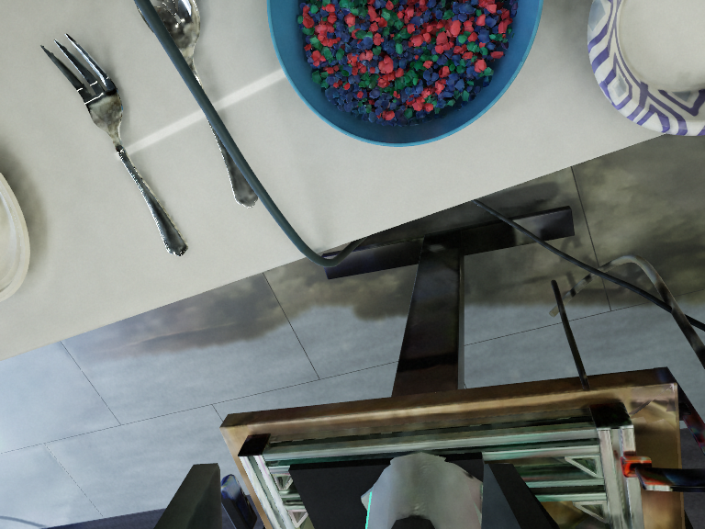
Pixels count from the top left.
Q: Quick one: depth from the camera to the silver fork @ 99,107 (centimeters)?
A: 44.8cm.
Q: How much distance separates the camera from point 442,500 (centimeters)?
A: 55.9cm.
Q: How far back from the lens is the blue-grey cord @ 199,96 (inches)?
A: 13.4in.
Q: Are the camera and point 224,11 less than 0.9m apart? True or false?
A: True.
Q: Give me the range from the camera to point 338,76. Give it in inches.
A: 13.7in.
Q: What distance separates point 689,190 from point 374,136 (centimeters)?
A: 115.1cm.
